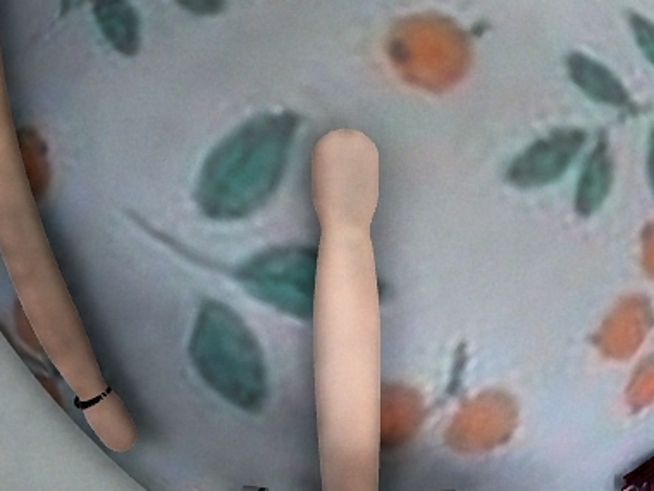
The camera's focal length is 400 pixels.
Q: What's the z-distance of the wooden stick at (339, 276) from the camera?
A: 8.6 centimeters
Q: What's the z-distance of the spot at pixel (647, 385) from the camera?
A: 9.9 centimeters
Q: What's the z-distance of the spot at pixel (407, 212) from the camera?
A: 9.7 centimeters
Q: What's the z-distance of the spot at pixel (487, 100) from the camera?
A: 9.0 centimeters
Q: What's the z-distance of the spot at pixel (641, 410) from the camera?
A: 10.1 centimeters
